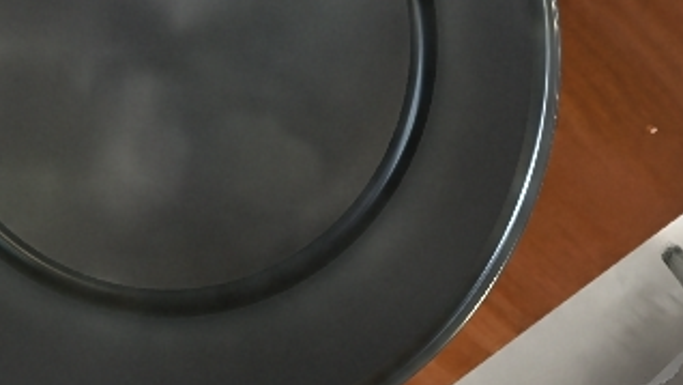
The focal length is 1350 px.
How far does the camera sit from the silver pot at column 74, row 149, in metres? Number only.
0.221
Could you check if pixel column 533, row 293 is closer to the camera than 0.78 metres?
Yes
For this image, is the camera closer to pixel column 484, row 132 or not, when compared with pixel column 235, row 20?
Yes
